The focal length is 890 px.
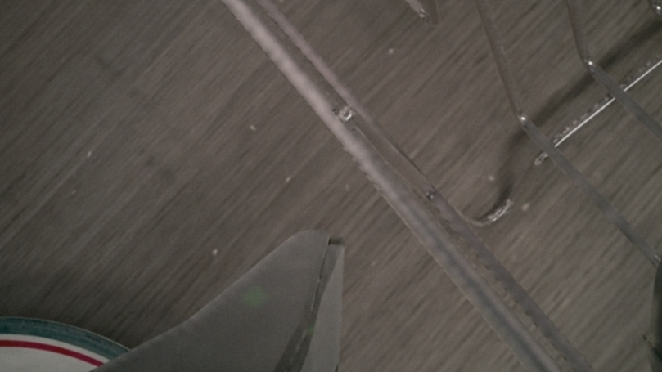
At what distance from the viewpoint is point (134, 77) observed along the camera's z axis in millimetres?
324

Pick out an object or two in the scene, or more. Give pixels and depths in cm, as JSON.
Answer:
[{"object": "metal wire dish rack", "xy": [374, 163], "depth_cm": 16.1}]

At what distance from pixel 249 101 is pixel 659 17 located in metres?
0.137

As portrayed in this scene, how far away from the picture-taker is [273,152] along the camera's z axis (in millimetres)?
299

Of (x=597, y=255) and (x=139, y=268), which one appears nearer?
(x=597, y=255)

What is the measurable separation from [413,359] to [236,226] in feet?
0.242

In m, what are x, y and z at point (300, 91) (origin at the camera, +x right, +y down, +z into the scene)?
(-0.006, -0.018, 0.171)

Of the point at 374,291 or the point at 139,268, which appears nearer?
the point at 374,291

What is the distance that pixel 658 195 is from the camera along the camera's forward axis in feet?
0.857

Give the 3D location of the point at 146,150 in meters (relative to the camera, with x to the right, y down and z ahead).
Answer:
(-0.064, -0.013, 0.312)

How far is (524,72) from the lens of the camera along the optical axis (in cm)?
28.6

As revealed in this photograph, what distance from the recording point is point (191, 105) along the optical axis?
0.314m

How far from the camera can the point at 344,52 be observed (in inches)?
12.03

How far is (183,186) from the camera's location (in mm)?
304

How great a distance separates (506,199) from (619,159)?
1.46 inches

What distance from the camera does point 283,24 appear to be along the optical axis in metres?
0.240

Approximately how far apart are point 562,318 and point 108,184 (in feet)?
0.523

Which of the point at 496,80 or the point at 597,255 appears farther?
the point at 496,80
